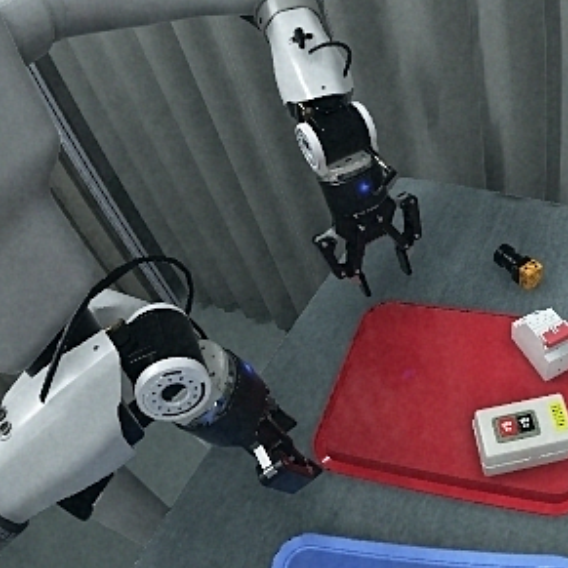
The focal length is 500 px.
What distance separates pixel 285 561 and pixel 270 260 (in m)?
1.133

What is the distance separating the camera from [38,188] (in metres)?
0.492

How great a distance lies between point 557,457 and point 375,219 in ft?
1.122

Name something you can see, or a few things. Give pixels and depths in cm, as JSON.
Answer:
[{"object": "off-white switch box", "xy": [531, 422], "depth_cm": 42.6}, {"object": "white circuit breaker", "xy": [545, 330], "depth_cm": 48.9}, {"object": "red tray", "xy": [412, 385], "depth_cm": 56.2}]

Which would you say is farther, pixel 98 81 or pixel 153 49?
pixel 98 81

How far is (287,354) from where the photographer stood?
2.272 ft

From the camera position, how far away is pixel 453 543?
1.443ft

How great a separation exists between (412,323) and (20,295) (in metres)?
0.474

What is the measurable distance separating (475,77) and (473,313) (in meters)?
0.419

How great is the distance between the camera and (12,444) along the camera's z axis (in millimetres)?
299

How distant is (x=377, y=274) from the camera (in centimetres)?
74.7

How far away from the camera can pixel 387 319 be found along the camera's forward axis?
2.118 feet

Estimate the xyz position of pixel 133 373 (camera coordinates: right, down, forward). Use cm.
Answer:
(-10.8, 6.1, 34.4)

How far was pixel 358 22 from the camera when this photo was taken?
0.768 meters

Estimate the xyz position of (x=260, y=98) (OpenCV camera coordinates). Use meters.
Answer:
(-0.056, -0.393, 1.020)

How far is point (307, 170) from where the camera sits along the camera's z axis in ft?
3.791

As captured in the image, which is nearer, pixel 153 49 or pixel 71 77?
pixel 153 49
